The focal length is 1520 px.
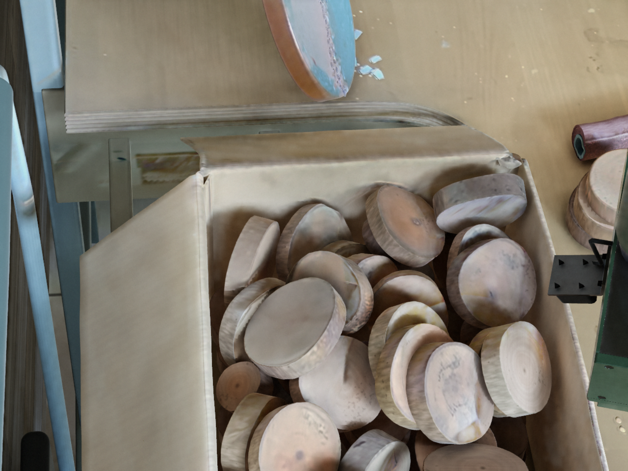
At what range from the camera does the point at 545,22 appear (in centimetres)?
139.7

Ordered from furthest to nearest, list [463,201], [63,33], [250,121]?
[63,33] > [250,121] > [463,201]

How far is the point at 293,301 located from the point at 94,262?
17.6 cm

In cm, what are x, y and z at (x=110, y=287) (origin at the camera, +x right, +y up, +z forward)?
(-15.4, -4.0, 115.2)

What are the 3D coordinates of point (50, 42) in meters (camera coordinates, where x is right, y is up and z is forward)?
(-0.228, 0.167, 1.309)

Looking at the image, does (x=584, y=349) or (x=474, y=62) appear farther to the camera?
(x=474, y=62)

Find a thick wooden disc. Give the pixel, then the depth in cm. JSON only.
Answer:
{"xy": [484, 198], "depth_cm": 114.9}

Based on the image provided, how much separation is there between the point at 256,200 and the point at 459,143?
0.557 ft

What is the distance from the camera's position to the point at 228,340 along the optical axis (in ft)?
3.667

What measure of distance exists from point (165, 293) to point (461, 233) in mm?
233

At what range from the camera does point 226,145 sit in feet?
4.017

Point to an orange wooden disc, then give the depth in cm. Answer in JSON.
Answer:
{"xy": [411, 239], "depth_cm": 115.8}

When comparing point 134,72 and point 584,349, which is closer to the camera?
point 584,349

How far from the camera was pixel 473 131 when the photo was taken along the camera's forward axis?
1262 mm

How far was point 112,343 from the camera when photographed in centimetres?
112.0

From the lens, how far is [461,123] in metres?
1.311

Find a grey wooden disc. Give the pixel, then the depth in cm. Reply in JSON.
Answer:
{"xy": [315, 326], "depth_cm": 107.1}

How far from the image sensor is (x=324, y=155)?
117.9cm

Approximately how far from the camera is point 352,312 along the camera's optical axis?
1101 millimetres

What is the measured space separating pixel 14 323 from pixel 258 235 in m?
0.653
